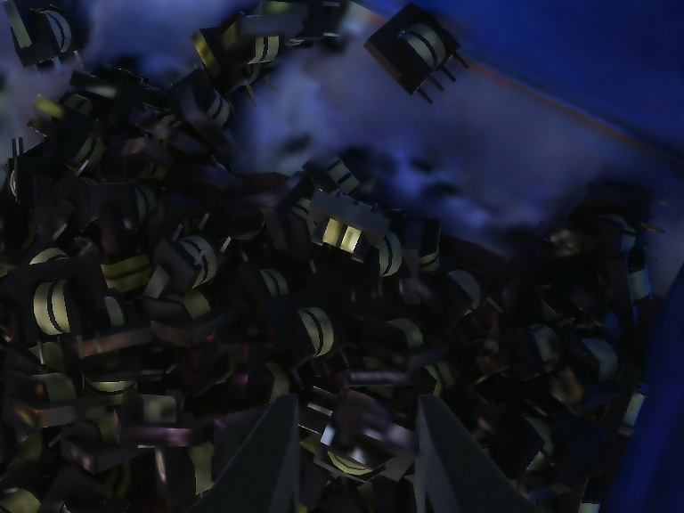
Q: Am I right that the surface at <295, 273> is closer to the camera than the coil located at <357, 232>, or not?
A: No
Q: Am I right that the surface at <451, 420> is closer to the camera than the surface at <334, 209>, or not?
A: Yes
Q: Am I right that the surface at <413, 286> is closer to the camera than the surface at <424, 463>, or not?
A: No
